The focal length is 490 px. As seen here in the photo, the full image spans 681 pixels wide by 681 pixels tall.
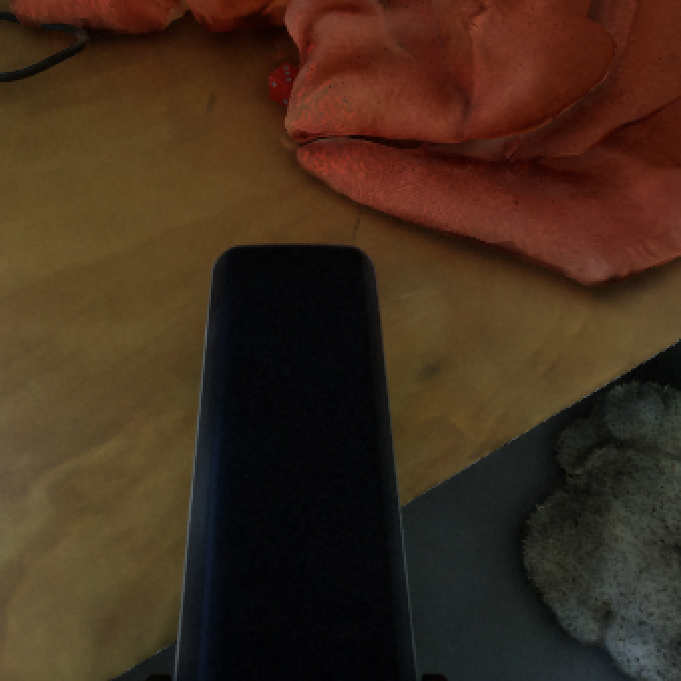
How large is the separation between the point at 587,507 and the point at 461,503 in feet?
0.282

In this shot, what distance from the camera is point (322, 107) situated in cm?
21.3

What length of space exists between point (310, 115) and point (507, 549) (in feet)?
1.109

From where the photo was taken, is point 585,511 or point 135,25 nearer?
point 135,25

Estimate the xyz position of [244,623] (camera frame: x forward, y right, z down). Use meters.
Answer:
(0.092, -0.018, 0.050)

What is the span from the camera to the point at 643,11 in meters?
0.207

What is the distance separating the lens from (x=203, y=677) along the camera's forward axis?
0.089 meters

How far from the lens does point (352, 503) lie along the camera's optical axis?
0.336 ft

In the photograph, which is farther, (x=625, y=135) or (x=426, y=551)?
(x=426, y=551)

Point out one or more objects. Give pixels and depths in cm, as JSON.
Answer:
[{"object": "black remote controller", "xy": [320, 583], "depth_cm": 9.6}, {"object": "stuffed plush animal", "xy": [601, 591], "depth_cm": 34.8}]

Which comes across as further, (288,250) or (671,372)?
(671,372)

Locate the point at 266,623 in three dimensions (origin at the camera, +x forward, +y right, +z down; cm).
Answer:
(9.2, -1.4, 5.0)

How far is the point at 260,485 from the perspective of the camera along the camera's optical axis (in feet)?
0.333

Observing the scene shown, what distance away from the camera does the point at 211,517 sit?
0.099 metres

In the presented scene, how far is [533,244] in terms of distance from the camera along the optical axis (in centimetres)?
21.1

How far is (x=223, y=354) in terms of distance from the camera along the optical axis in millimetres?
114

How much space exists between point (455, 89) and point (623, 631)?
1.134 ft

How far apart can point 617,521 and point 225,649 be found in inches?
12.84
